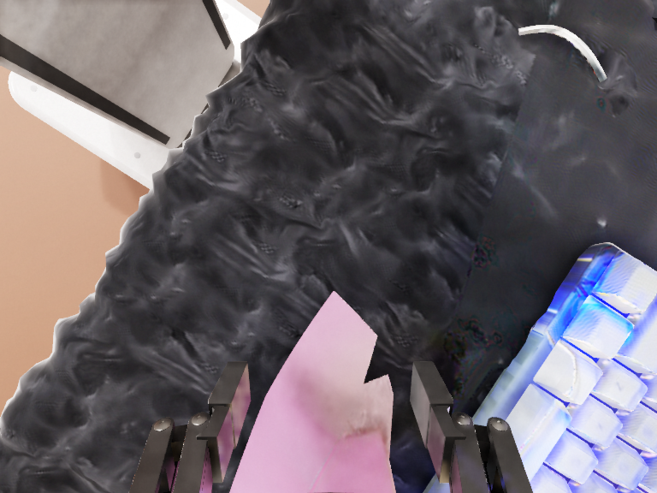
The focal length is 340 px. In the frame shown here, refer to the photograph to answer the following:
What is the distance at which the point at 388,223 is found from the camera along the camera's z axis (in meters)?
0.158

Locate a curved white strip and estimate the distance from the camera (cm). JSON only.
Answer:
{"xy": [524, 30], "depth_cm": 15.2}

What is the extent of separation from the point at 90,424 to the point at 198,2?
0.504 meters

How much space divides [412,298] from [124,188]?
0.972 metres

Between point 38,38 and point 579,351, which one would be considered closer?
point 579,351

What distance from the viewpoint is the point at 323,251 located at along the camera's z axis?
0.156 meters

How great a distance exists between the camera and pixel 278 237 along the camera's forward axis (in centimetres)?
15.4

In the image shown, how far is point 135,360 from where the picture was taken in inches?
6.22

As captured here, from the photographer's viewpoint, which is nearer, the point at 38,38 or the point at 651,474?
the point at 651,474

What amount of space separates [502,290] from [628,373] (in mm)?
60

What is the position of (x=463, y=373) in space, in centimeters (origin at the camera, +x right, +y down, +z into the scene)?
(6.7, 6.4, 16.8)

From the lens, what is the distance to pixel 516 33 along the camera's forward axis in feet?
0.498

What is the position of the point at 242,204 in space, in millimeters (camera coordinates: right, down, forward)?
(-39, -19, 152)

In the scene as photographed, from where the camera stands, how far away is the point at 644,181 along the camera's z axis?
6.52 inches

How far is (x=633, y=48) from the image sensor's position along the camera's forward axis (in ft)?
0.508

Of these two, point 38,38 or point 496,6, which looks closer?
point 496,6

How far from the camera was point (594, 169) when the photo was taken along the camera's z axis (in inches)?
6.29

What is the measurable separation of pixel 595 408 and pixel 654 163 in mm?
120
